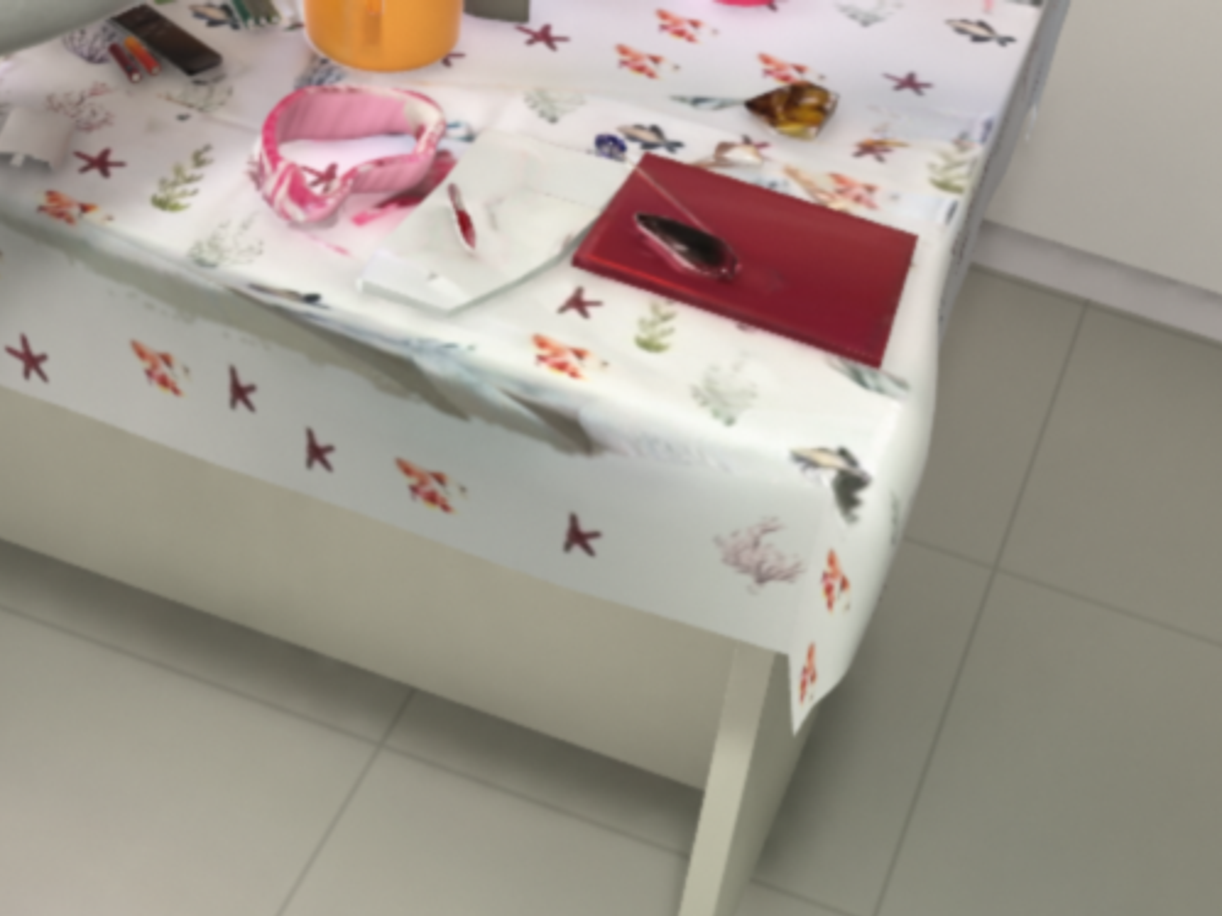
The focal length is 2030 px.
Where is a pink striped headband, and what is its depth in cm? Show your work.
Location: (341, 118)
Edges: (259, 154), (435, 154)
Size in pixels = 435 − 259 = 176 px
Actual size ≈ 12.7 cm
Distance = focal length × actual size / size in pixels = 2030 × 12.7 / 176 = 146.5 cm
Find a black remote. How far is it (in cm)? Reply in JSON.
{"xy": [179, 50], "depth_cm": 158.4}
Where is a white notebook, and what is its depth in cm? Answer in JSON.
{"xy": [520, 189], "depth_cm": 152.4}
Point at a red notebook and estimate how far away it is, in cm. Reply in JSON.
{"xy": [806, 277], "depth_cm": 149.8}
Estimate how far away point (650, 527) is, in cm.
143.8
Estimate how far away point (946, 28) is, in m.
1.773
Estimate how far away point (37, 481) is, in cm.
250.1
